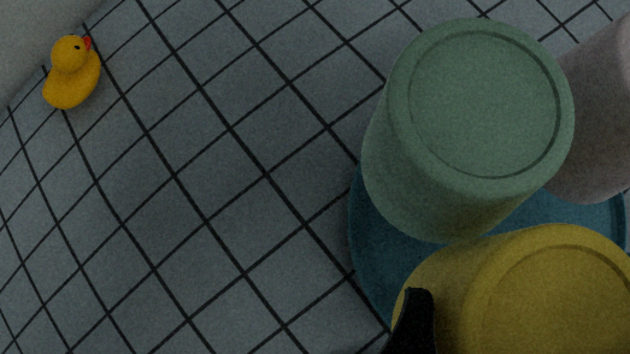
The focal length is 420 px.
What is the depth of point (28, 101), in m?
0.246
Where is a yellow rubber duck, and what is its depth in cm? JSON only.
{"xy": [83, 71], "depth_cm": 23.0}
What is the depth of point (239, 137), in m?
0.248
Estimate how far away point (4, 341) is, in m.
0.226
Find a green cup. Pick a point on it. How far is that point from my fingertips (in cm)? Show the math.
Where the fingertips would meet: pixel (527, 310), depth ≈ 11.6 cm
Green cup: pixel (470, 81), depth ≈ 10.9 cm
Ahead = object depth - fingertip depth = 10.9 - 11.6 = -0.7 cm
Right of the fingertips ≈ -1.9 cm
Down from the fingertips ≈ -6.5 cm
Straight-line distance = sqrt(ahead^2 + right^2 + down^2) = sqrt((-0.7)^2 + (-1.9)^2 + (-6.5)^2) = 6.8 cm
